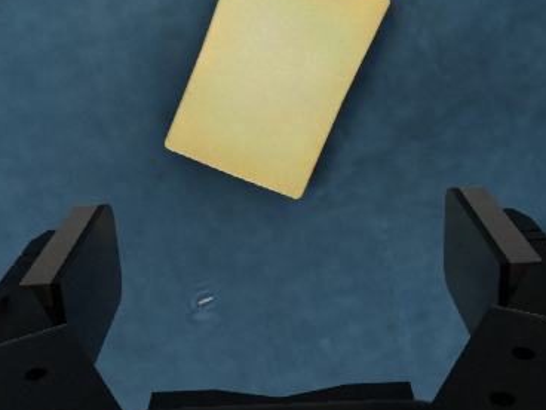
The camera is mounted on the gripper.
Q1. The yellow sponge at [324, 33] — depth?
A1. Close to 327 millimeters.

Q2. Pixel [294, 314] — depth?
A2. Close to 386 millimeters.

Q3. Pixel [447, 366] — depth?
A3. Close to 394 millimeters.

